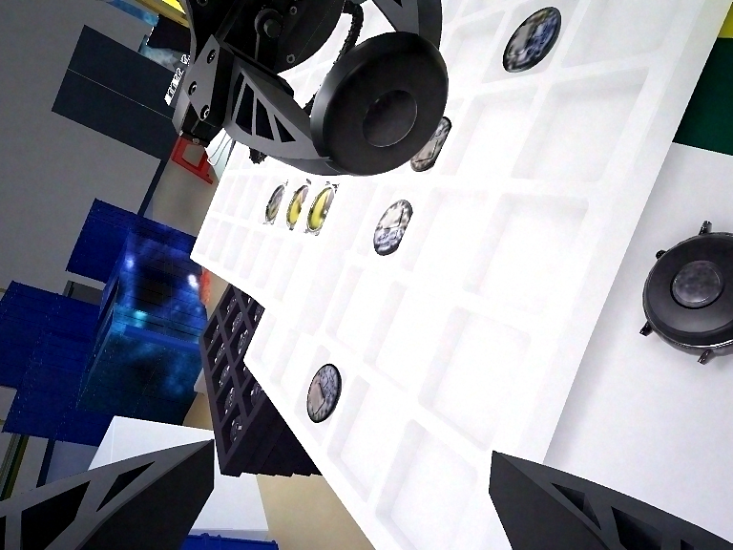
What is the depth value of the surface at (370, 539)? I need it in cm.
The surface at (370, 539) sits about 31.8 centimeters away.
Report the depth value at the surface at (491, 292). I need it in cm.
Its depth is about 31.9 centimeters.
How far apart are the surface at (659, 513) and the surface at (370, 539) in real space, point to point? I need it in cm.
Approximately 27.1 centimeters.
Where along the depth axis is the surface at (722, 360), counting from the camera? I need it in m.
Around 0.216 meters.
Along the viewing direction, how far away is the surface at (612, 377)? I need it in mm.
Around 253 millimeters.
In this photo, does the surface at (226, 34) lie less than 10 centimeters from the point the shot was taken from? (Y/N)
N
